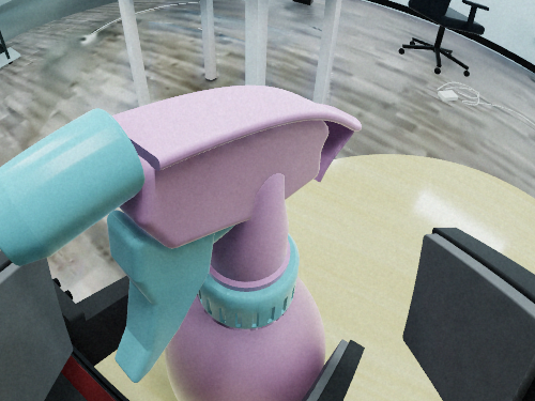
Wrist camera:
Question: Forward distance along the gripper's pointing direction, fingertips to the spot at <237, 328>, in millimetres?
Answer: 18

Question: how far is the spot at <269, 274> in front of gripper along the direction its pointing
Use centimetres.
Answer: 1.1

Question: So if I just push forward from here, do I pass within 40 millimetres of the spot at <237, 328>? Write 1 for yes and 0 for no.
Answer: 1

